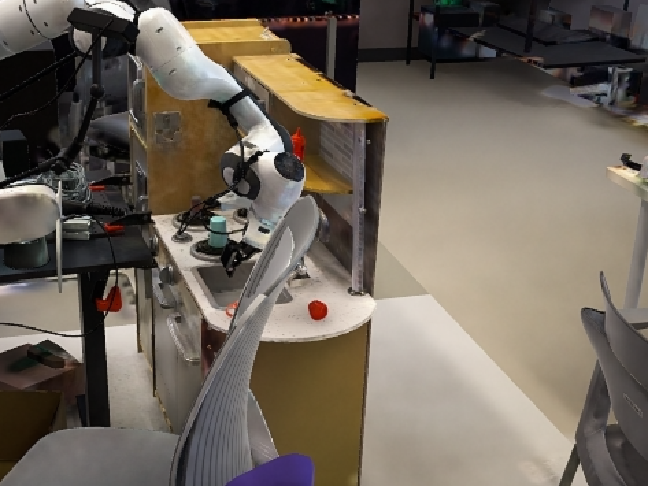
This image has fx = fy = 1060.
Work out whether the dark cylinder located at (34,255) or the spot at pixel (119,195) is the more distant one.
The spot at pixel (119,195).
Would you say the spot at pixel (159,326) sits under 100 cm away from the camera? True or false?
false
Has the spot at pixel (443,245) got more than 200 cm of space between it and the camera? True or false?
true
